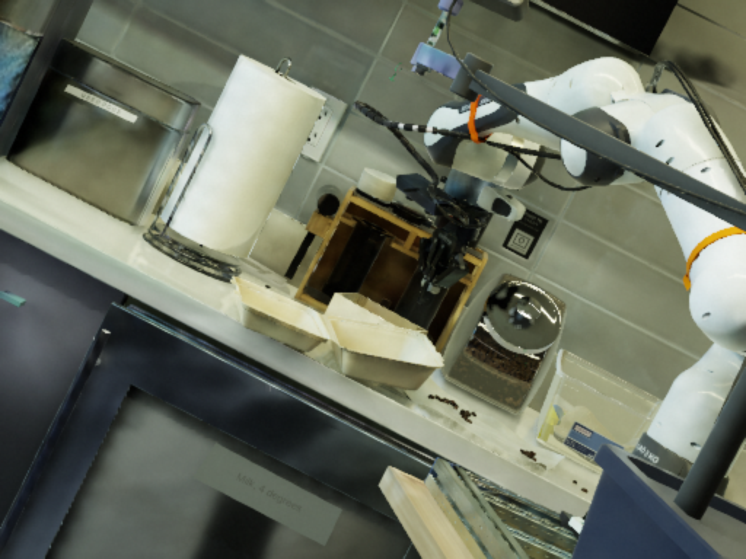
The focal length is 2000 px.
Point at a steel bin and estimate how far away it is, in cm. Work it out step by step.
Location: (93, 128)
Opposite edges: (26, 115), (166, 181)
Size in pixels = √((166 - 26)² + (181 - 115)²) = 155 px
Physical size ≈ 24.3 cm
Distance = focal length · physical size / size in pixels = 2000 · 24.3 / 155 = 313.5 cm
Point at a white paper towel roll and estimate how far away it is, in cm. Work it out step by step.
Location: (248, 181)
Opposite edges: (209, 143), (286, 181)
Size in pixels = √((286 - 209)² + (181 - 143)²) = 86 px
Physical size ≈ 13.4 cm
Distance = focal length · physical size / size in pixels = 2000 · 13.4 / 86 = 311.6 cm
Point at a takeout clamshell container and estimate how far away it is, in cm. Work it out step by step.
Location: (394, 354)
Opposite edges: (237, 309), (435, 369)
Size in pixels = √((435 - 237)² + (369 - 309)²) = 207 px
Physical size ≈ 28.8 cm
Distance = focal length · physical size / size in pixels = 2000 · 28.8 / 207 = 278.3 cm
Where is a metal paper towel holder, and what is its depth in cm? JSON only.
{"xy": [203, 251], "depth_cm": 308.3}
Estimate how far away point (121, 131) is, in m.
3.139
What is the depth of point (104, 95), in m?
3.139
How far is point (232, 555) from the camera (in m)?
2.814
